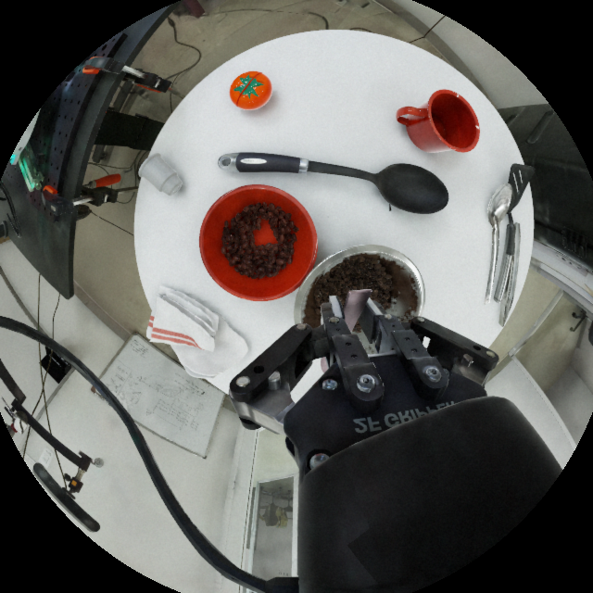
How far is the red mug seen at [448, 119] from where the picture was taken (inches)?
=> 7.8in
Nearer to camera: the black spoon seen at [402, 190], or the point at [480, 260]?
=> the black spoon seen at [402, 190]
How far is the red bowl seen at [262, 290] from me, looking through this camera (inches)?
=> 12.8in
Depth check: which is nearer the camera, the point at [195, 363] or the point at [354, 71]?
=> the point at [354, 71]
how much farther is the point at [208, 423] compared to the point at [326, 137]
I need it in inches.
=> 42.6in
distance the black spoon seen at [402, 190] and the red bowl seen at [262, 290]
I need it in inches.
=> 10.5in
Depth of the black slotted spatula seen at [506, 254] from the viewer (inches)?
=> 12.0in
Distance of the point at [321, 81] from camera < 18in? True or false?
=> true
